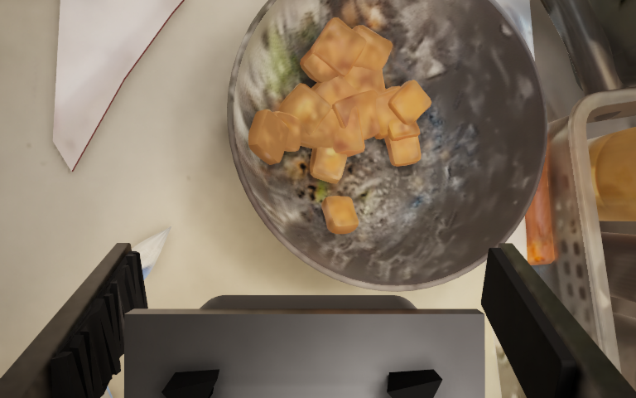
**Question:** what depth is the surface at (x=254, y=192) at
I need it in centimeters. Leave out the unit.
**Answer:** 25.1

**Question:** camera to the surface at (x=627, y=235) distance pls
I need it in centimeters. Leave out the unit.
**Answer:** 36.3

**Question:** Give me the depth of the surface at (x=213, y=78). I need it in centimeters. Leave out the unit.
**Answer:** 30.9

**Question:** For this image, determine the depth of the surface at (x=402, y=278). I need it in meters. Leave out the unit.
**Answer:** 0.271

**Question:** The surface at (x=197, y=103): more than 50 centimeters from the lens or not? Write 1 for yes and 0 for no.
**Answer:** 0

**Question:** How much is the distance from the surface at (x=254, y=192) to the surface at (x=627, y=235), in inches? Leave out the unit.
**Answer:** 10.7

